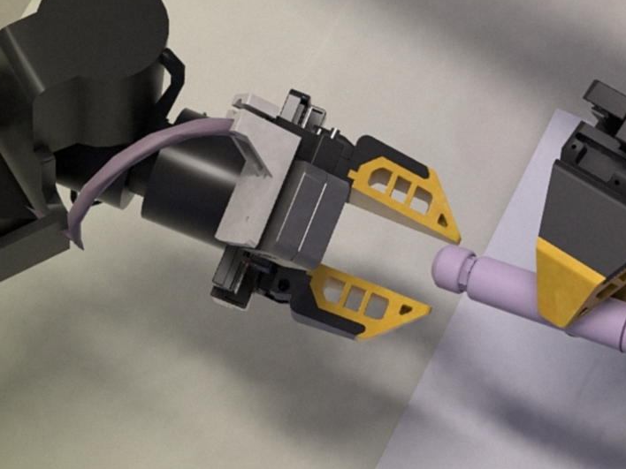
Is pixel (24,138) nearer to the camera than pixel (339,51), or the other way round?
Pixel (24,138).

camera to pixel (327,196) distance pls
Use metres.
Around 0.700 metres.

Checking: how far is pixel (359,83) from my camera right now? Use metres.
Around 0.996 metres.

How far into the scene is pixel (110,64), counting from the camera? Use metres.
Around 0.701 metres.

depth from camera for pixel (19,33)
Use metres.
Around 0.701 metres.

What distance is pixel (262,129) from the camera at? Use metres.
Around 0.698 metres.

